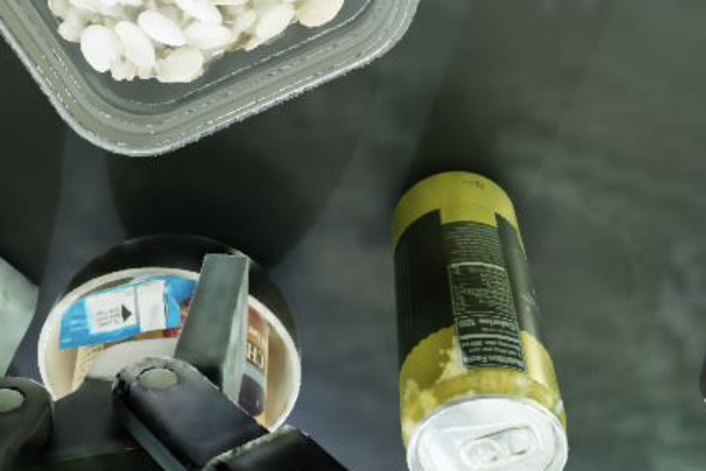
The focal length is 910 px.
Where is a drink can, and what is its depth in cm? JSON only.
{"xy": [466, 364], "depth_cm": 30.4}
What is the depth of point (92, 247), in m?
0.440
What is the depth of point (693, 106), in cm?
39.2
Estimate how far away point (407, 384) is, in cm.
32.0
